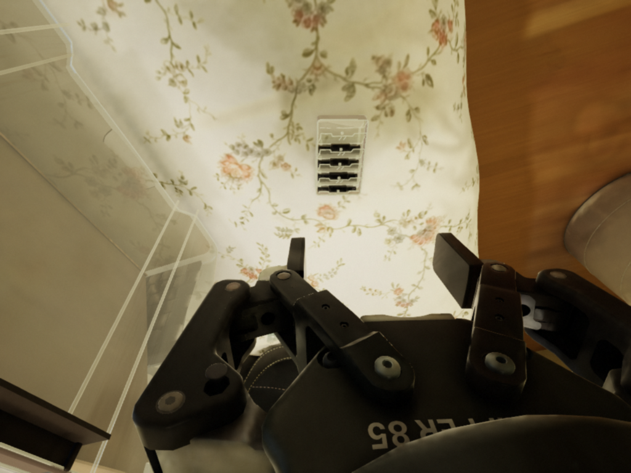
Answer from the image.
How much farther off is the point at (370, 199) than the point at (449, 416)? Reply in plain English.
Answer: 27 cm farther.
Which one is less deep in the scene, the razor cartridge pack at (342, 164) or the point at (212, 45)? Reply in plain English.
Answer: Looks like the point at (212, 45).
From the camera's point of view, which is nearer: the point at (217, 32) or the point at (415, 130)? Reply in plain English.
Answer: The nearer one is the point at (217, 32).
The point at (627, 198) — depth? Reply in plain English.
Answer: 109 cm from the camera.
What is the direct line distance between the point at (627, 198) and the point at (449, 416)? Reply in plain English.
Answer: Roughly 148 cm in a straight line.
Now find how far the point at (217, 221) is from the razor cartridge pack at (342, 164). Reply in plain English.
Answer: Close to 16 cm.
